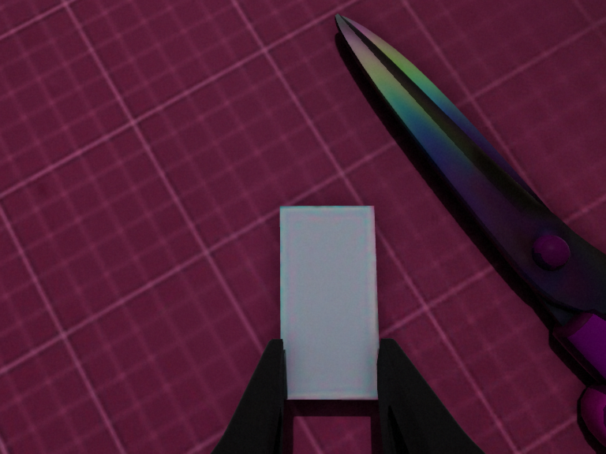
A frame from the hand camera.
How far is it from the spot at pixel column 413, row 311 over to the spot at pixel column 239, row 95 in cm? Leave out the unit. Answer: 9.0
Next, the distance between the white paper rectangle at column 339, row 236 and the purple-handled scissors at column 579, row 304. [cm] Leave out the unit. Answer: 7.3
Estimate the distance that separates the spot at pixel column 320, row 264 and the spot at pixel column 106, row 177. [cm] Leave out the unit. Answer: 7.7
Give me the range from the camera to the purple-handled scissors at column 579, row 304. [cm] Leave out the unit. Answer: 11.9
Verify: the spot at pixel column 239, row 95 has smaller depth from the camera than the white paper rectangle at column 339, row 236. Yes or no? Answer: no
